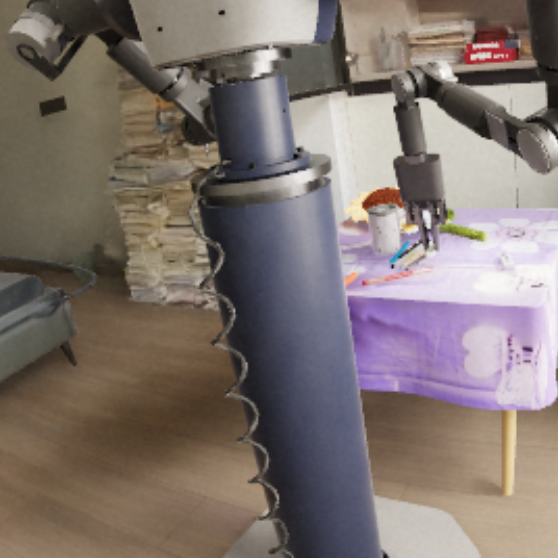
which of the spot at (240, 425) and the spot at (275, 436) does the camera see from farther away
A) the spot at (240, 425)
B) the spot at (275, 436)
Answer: A
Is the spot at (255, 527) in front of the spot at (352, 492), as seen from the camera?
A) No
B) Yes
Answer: A
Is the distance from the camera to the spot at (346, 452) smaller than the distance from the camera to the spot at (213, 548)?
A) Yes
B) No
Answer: A
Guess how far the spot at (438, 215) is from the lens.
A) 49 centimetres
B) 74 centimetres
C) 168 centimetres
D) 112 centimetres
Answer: D
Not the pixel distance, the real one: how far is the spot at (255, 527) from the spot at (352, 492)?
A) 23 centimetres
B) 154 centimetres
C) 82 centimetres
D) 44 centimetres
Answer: D
